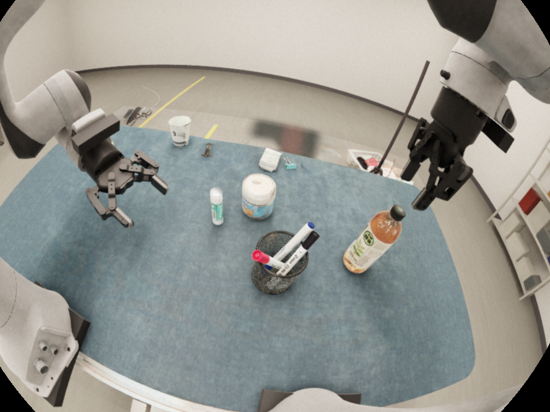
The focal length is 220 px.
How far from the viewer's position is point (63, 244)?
0.34 meters

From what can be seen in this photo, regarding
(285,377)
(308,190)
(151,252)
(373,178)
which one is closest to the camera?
(285,377)

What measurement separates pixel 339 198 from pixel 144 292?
54.4 centimetres

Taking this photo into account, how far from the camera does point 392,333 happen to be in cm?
36.8

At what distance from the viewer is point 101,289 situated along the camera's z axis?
317 mm

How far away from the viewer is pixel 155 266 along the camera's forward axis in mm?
385

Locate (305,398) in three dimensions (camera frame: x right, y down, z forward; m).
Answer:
(0.047, 0.284, 0.235)

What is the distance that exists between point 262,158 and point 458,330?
75.4 centimetres

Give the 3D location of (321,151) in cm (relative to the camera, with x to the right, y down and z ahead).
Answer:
(48.1, -56.5, 219.7)

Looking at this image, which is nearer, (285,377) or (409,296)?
(285,377)

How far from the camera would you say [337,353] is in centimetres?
33.5

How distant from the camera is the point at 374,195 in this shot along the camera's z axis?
660 mm

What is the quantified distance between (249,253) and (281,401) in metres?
0.30

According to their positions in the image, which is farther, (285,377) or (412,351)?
(412,351)

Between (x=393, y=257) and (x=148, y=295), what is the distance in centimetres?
56.8

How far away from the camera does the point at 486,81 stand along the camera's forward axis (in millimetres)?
129

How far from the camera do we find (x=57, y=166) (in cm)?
48.3
